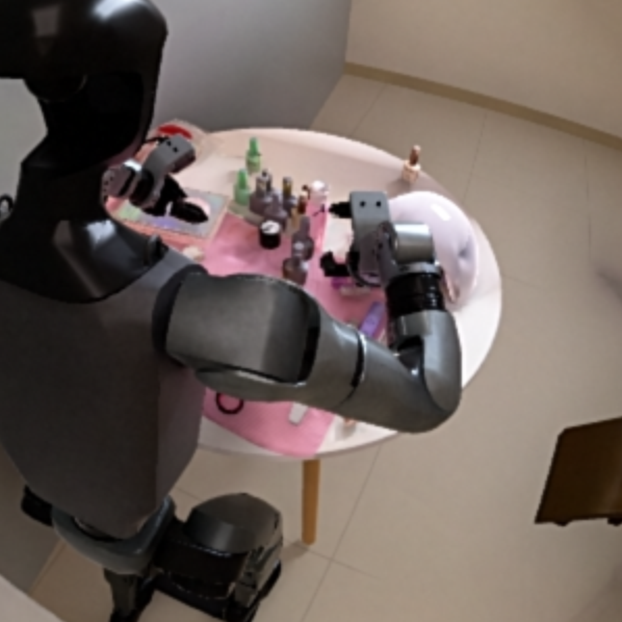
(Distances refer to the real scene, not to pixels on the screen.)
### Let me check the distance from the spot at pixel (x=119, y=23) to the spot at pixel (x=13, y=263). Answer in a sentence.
In the real scene, the spot at pixel (x=119, y=23) and the spot at pixel (x=13, y=263) are separated by 17.0 cm, point to point.

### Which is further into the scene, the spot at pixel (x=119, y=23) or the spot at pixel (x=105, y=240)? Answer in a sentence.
In this photo, of the spot at pixel (x=119, y=23) and the spot at pixel (x=105, y=240), the more distant one is the spot at pixel (x=105, y=240).

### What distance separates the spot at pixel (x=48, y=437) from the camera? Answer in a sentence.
The distance from the camera to the spot at pixel (x=48, y=437) is 39.4 cm.

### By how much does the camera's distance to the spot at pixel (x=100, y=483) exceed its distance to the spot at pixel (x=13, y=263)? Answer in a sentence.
The distance from the camera to the spot at pixel (x=100, y=483) exceeds that to the spot at pixel (x=13, y=263) by 8.9 cm.

